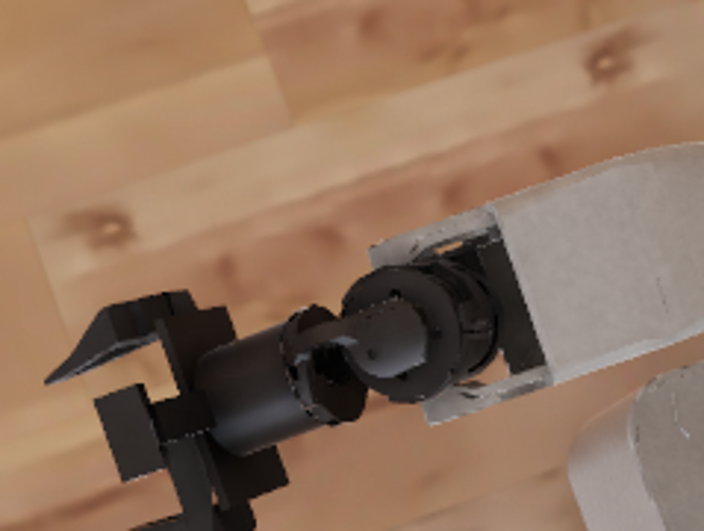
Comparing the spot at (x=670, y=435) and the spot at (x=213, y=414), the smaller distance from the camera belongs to the spot at (x=213, y=414).
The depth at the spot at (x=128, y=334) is 911 mm.
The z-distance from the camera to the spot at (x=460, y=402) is 848 mm.
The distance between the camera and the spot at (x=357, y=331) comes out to 839 mm.
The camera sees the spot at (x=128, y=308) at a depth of 920 mm.
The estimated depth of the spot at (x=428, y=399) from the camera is 852 mm.
